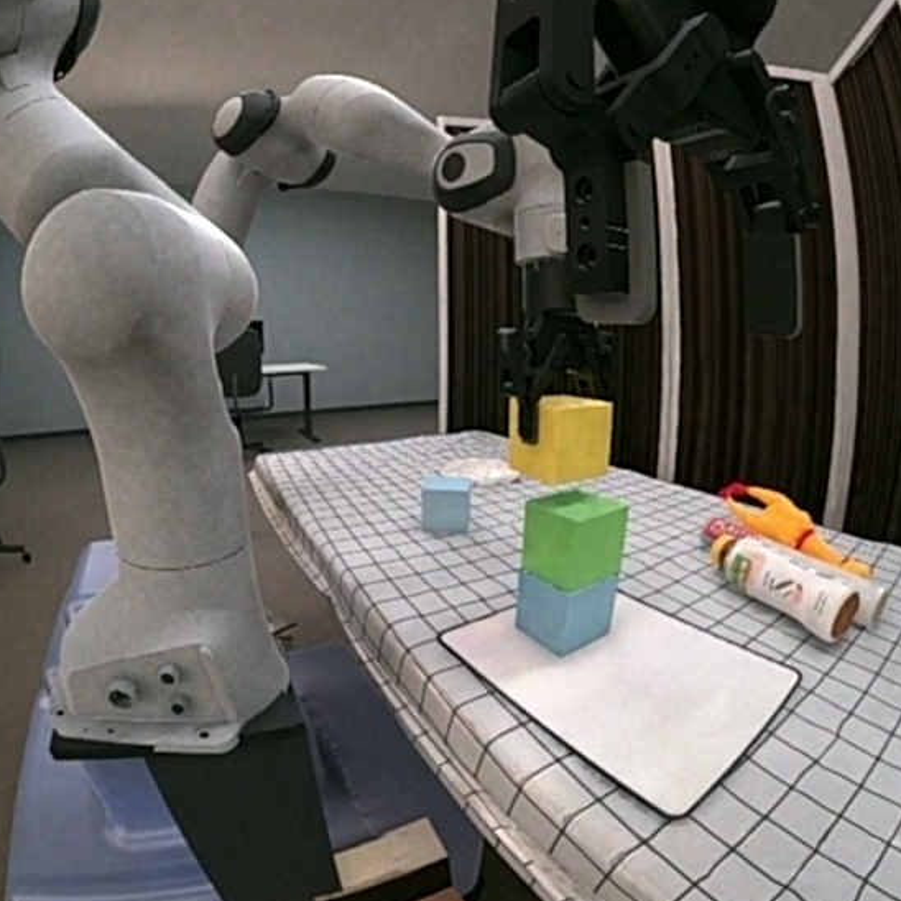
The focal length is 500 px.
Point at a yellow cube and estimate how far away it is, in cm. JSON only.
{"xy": [572, 443], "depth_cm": 43.0}
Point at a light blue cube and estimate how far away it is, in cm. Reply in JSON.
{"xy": [452, 495], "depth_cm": 73.0}
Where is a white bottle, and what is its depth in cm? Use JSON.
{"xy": [824, 602], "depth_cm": 36.0}
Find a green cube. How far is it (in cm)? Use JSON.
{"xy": [556, 546], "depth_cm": 42.1}
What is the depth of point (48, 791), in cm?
46.1
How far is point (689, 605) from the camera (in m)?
0.487
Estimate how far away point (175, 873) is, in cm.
38.5
